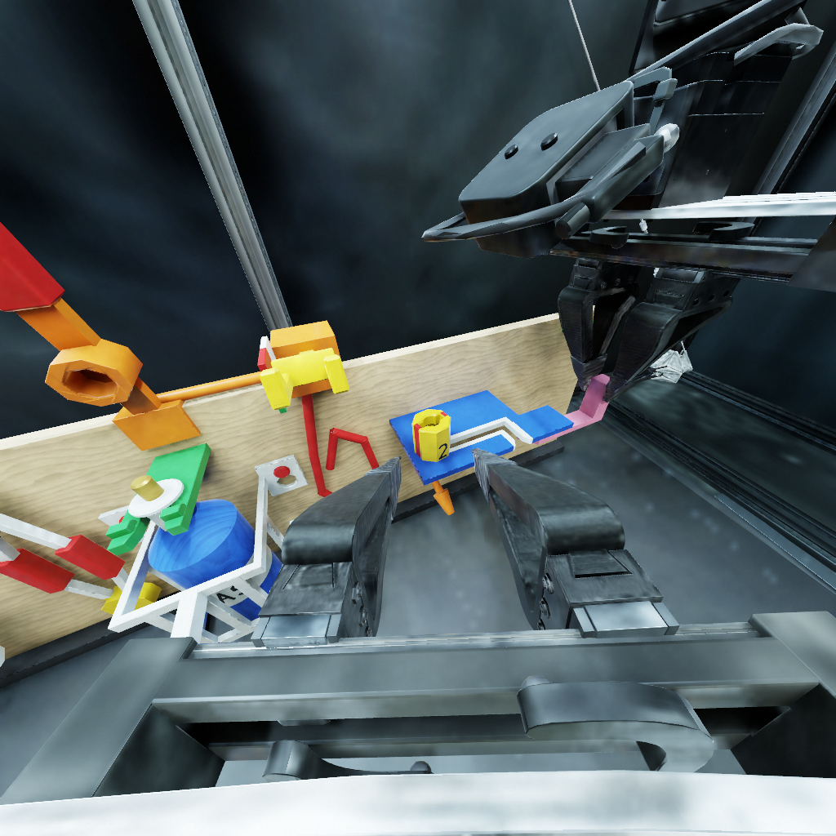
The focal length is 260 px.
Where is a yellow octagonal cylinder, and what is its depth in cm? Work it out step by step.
Location: (438, 439)
Edge pixels: (431, 409), (431, 461)
Size in the image = 461 - 409 = 52 px
Actual size: about 3.5 cm
Depth = focal length * actual size / size in the image = 260 * 3.5 / 52 = 17.5 cm
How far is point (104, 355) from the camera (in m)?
0.117
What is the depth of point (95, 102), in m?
0.175
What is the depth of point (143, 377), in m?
0.275
